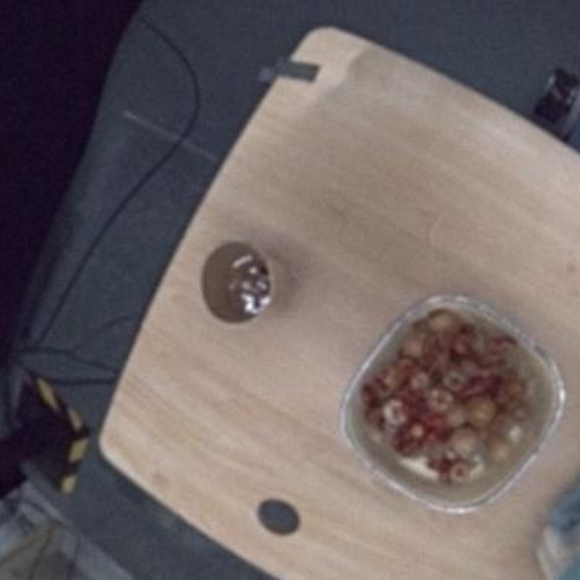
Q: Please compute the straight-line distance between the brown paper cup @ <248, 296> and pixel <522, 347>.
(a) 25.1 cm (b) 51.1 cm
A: a
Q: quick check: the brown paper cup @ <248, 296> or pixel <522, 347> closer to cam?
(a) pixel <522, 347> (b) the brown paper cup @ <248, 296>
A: a
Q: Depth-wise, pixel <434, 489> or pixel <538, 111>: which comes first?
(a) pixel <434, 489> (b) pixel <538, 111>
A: a
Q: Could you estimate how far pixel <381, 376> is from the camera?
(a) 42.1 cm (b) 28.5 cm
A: b
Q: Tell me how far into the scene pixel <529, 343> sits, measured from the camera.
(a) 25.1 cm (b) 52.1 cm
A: a
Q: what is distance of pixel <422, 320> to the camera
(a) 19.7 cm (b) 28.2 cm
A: b
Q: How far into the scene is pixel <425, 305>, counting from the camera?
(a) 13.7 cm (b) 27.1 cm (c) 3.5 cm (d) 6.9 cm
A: b
